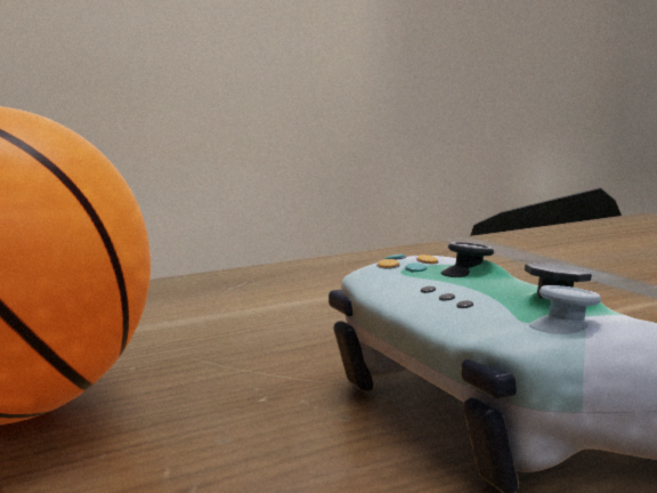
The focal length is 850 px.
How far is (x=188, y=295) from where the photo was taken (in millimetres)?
502

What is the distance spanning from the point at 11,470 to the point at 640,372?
0.20 meters

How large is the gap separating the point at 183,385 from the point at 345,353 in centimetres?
7.1

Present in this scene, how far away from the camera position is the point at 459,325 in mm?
265

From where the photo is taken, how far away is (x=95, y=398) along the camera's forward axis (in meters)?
0.34

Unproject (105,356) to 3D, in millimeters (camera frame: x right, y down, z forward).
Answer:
(-79, 39, 299)

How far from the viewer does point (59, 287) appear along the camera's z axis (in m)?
0.27

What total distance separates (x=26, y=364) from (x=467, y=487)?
0.14 metres

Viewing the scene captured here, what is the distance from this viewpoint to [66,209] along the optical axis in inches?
10.85

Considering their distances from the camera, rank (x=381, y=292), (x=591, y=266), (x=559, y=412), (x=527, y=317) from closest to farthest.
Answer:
(x=559, y=412), (x=527, y=317), (x=381, y=292), (x=591, y=266)

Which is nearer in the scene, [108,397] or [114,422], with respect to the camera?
[114,422]

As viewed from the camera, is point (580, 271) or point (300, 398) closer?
point (580, 271)

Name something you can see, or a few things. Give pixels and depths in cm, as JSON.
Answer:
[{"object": "orange ball", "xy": [15, 321], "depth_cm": 26.5}]

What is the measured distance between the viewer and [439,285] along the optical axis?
12.02 inches

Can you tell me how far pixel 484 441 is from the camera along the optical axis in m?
0.24

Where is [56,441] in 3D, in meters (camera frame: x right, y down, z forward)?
(-0.096, 0.068, 0.298)

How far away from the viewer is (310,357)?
14.91 inches

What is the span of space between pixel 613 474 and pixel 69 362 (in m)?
0.18
